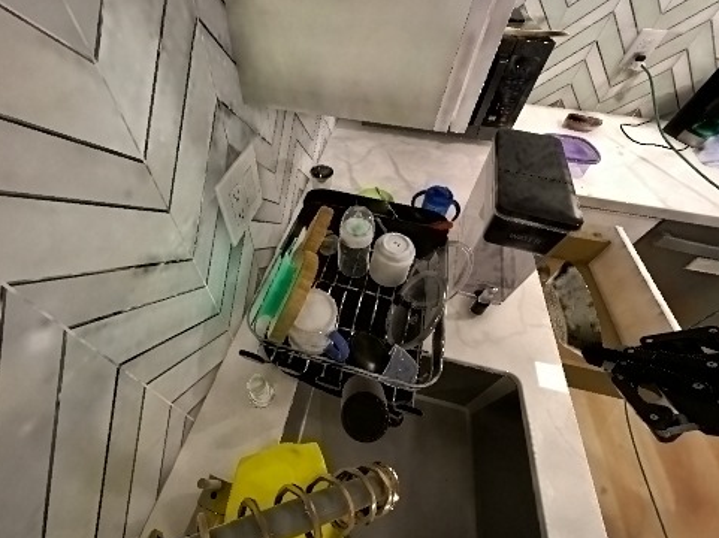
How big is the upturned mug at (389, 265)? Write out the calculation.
Physical span ≈ 11.0 cm
Endpoints: (383, 285), (400, 233)
Apparent span = √((400 - 383)² + (285 - 233)²) = 55 px
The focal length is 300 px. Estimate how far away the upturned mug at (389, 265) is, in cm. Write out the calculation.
Distance = focal length × physical span / apparent span = 300 × 11.0 / 55 = 60.0 cm
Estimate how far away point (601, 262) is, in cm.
96.1
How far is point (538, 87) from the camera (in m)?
1.303
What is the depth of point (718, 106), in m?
1.090
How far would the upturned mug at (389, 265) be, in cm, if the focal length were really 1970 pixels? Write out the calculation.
Distance = focal length × physical span / apparent span = 1970 × 11.0 / 55 = 394.0 cm
